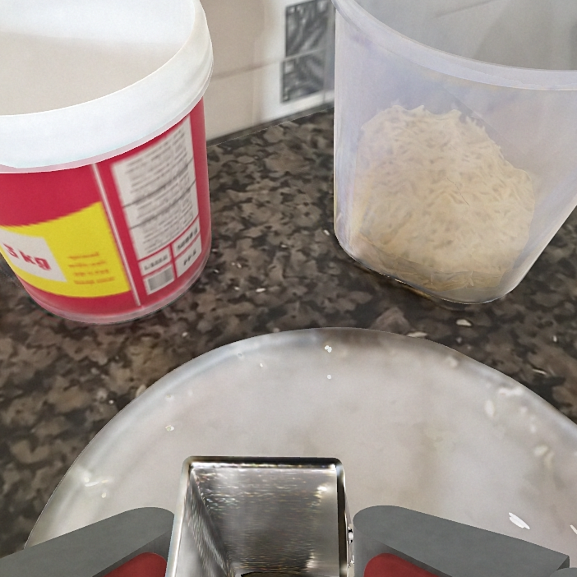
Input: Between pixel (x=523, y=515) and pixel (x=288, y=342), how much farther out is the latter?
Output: It's 57 millimetres deeper.
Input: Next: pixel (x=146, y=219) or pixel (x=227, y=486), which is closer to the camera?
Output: Pixel (x=227, y=486) is nearer.
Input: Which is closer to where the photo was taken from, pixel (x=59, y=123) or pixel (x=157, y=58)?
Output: I'd say pixel (x=59, y=123).
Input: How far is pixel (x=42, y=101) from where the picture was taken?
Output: Pixel (x=42, y=101) sits about 435 millimetres away.
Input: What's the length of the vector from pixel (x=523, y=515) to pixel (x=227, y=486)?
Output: Somewhere around 239 millimetres.
